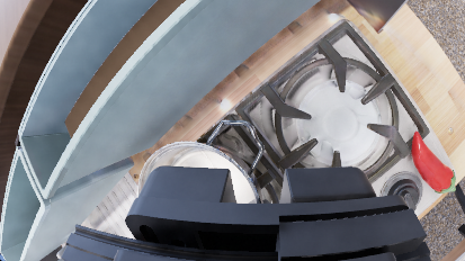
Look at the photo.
**How far should you strafe to line up with the red pepper (centimetres)? A rough figure will do. Answer in JSON. Count left as positive.**
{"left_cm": -16}

